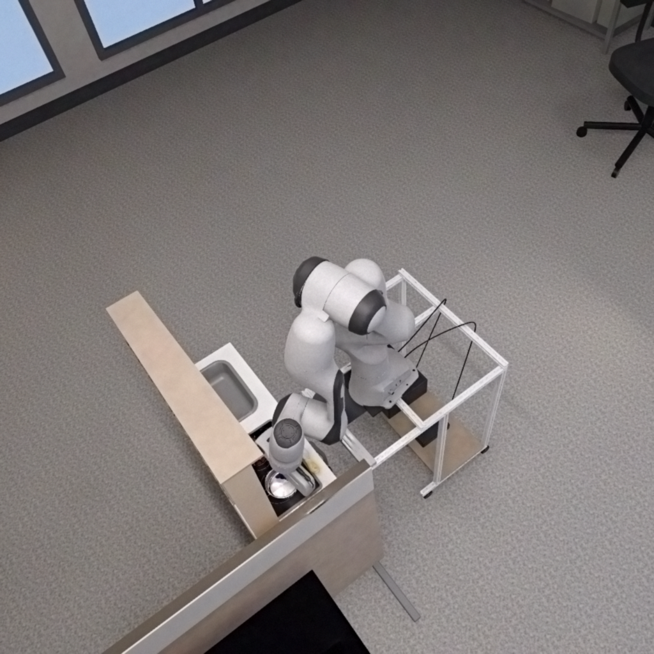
[request] How far off is the point at (177, 522) from whoever took this picture? In meters, please.
[reply] 2.47 meters
[request] If I'm looking through this camera, how far away is the point at (218, 415)? In meters, please.
[reply] 1.46 meters
[request] Between the point at (218, 415) and the point at (650, 649), how far is it? In meters, please.
[reply] 1.69 meters
[request] Say whether the point at (650, 649) is located less than 0.9 meters from the camera that shot this.
[reply] no
